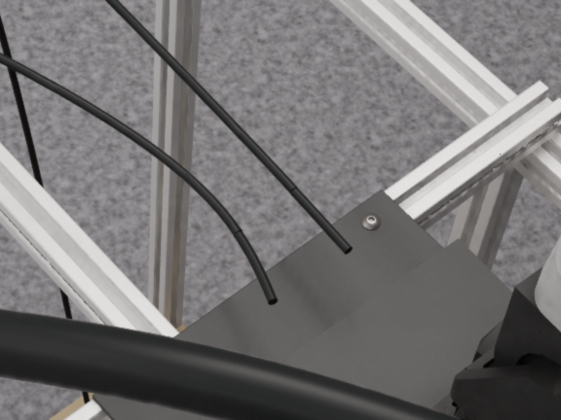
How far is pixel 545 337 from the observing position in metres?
0.53

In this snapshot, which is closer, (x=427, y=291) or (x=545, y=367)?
(x=545, y=367)

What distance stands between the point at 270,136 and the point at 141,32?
2.704 feet

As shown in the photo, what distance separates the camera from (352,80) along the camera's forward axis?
5.254 feet

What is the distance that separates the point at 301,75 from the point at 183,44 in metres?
0.56

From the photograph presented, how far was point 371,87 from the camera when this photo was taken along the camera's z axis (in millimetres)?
1599

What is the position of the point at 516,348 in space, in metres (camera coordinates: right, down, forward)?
(0.077, 0.046, 0.553)

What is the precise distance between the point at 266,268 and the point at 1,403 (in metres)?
0.26

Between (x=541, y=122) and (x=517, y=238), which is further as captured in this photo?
(x=517, y=238)

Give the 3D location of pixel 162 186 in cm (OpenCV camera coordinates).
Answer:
(-8.3, -1.7, 118.1)

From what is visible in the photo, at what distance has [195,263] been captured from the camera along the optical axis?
4.839 feet

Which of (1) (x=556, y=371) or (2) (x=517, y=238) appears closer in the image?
(1) (x=556, y=371)

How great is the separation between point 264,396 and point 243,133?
1.434 ft

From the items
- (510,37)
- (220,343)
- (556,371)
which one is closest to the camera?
(556,371)

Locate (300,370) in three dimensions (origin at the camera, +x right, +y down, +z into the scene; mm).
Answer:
(3, 27, 283)

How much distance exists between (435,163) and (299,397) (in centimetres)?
48.9

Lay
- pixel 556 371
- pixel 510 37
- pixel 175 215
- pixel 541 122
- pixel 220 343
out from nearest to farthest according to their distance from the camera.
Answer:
pixel 556 371 → pixel 220 343 → pixel 541 122 → pixel 175 215 → pixel 510 37

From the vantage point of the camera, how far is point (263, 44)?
1617 millimetres

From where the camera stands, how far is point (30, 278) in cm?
145.4

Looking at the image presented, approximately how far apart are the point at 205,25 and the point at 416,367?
38.42 inches

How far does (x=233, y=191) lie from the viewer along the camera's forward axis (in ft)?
4.99

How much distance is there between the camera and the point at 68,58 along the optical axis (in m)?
1.59

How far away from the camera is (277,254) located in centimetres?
148.7
